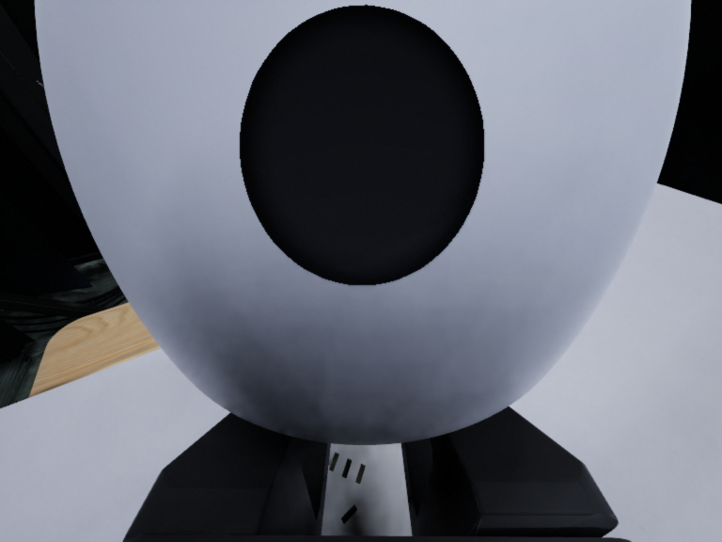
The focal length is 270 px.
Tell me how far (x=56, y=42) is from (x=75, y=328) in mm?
354

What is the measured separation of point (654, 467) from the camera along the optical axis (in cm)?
15.6

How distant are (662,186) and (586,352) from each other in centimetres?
41.2

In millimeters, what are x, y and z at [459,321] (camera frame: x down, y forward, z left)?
(4, 20, -8)

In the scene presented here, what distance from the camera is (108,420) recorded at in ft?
0.582

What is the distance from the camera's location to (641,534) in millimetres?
136

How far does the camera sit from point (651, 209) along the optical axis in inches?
14.51

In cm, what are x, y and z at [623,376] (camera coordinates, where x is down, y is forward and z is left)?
(7.8, 19.6, -19.4)

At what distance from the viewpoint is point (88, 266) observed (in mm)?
1189

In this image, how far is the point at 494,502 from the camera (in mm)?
35

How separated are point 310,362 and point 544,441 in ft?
0.151

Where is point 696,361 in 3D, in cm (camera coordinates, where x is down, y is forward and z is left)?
(7.0, 20.4, -25.8)

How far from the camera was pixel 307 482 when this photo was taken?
0.267 ft

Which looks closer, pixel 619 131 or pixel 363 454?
pixel 619 131

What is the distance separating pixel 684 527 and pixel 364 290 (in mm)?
245

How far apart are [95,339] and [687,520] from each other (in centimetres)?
43.7

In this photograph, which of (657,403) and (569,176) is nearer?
(569,176)

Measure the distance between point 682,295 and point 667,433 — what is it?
16.1 cm

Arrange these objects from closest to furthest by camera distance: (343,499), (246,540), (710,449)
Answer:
(246,540) < (343,499) < (710,449)

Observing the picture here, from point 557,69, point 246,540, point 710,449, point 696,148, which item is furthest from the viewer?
point 696,148

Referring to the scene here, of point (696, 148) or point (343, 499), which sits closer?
point (343, 499)

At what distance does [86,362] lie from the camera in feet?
0.752

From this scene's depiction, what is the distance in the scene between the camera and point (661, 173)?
3.185ft
